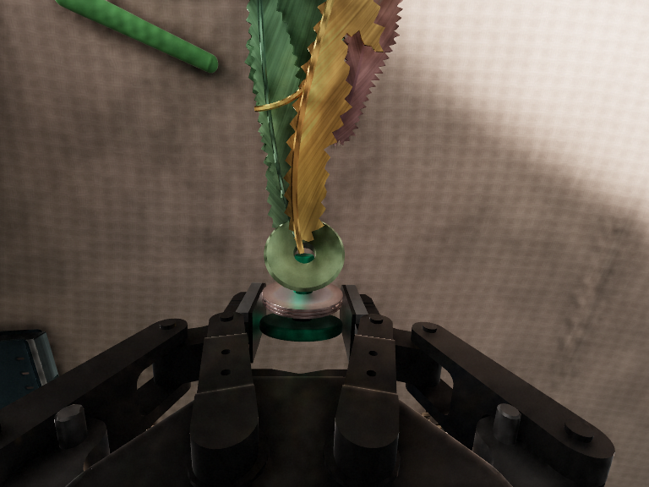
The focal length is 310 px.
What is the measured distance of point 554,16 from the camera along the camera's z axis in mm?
189

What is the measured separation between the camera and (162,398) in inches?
3.87

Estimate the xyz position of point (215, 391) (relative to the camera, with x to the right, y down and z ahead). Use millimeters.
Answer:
(-23, 31, 65)

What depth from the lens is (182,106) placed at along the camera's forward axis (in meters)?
0.194

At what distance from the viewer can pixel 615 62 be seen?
196 mm

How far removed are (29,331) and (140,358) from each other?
0.721 ft

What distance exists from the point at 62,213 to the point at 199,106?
0.394 feet

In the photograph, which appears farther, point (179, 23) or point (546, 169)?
point (546, 169)

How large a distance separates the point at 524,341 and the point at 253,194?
0.239 metres

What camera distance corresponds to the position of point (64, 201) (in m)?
0.207

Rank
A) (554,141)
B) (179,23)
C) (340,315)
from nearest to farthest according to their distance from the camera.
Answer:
(340,315)
(179,23)
(554,141)

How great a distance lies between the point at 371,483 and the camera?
0.054 meters

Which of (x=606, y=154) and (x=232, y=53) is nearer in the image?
(x=232, y=53)

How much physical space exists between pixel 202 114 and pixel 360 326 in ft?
0.552

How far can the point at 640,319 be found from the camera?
244 millimetres

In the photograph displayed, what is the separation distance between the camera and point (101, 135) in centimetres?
19.7

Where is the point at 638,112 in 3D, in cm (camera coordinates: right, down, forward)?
(20.9, -8.7, 20.5)
